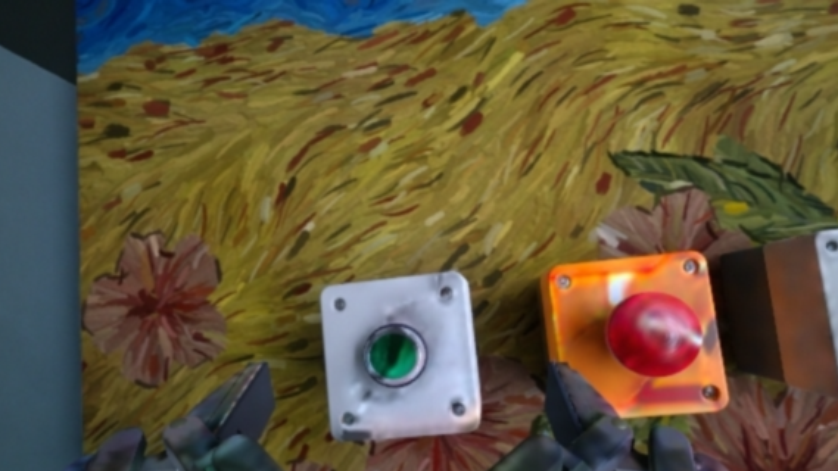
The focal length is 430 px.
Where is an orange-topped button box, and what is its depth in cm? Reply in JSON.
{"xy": [659, 318], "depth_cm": 17.9}
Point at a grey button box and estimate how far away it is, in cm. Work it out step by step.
Location: (420, 337)
Opposite edges: (393, 278), (407, 436)
Span in pixels = √((407 − 393)² + (436 − 278)²) = 159 px
Physical span ≈ 7.5 cm
Distance from the camera = focal length × physical span ÷ span in pixels = 430 × 7.5 ÷ 159 = 20.3 cm
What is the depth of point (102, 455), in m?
0.10
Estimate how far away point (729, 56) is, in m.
0.28
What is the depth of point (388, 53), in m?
0.30
